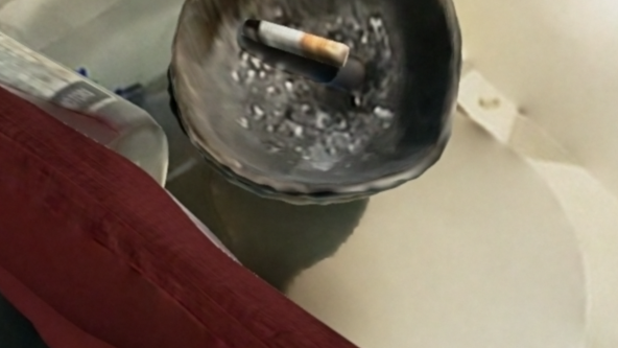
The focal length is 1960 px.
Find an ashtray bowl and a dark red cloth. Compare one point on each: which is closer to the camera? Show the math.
Ashtray bowl: at (385, 4), depth ≈ 70.8 cm
Dark red cloth: at (96, 223), depth ≈ 52.3 cm
Compare the depths: 52.3 < 70.8
Closer: dark red cloth
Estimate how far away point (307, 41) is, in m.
0.701
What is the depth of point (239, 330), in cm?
52.2
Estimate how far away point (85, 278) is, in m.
0.519
